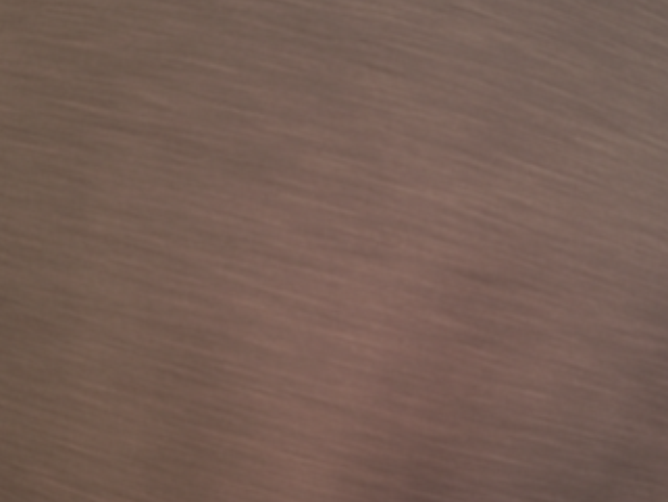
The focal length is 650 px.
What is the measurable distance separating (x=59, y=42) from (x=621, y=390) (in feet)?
0.635

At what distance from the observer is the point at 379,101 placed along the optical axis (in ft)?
0.568

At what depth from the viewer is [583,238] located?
17.1 cm

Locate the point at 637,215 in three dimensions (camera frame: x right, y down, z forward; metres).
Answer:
(0.086, -0.012, 0.171)

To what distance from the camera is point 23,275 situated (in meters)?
0.175

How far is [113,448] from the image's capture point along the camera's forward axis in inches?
6.86

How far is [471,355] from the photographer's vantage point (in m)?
0.172

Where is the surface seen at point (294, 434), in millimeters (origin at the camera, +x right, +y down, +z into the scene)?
(-11, 50, 173)

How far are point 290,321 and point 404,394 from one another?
37 mm

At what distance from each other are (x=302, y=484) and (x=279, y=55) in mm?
119

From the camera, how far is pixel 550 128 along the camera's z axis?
0.172 meters

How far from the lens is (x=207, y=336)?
0.570 feet

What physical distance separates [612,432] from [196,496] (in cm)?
12.3

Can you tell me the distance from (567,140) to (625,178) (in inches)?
0.80

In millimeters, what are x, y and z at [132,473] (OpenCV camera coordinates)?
(-60, 63, 174)

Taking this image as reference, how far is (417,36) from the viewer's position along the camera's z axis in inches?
6.81

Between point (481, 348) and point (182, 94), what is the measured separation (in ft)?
0.356

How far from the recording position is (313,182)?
17.3 centimetres
